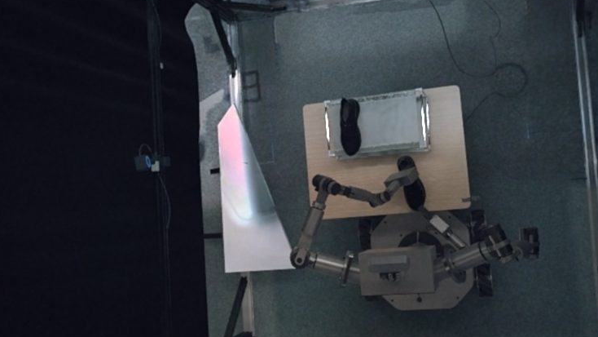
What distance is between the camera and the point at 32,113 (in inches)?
104.13

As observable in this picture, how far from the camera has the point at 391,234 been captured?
350.5cm

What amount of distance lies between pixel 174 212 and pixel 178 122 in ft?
1.78

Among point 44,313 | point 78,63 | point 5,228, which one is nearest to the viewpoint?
point 5,228

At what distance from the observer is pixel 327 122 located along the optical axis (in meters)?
3.12

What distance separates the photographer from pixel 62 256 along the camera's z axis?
275.7 centimetres

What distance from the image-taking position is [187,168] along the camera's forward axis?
13.097 ft

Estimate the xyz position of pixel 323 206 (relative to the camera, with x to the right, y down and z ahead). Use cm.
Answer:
(10.5, 15.9, 272.7)

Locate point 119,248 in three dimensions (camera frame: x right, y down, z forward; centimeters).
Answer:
(-88.6, 39.4, 317.5)

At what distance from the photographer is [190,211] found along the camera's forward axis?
3975 millimetres

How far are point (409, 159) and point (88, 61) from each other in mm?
1591

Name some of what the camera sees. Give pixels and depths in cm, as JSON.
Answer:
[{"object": "black sneaker", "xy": [350, 149], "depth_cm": 302.0}]

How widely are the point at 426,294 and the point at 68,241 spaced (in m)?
1.83

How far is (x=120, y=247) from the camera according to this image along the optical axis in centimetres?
318.7

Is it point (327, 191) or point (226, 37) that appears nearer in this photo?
point (327, 191)

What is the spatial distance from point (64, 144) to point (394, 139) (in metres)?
1.49

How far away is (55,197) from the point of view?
2.75 m

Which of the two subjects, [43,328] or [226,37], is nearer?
[43,328]
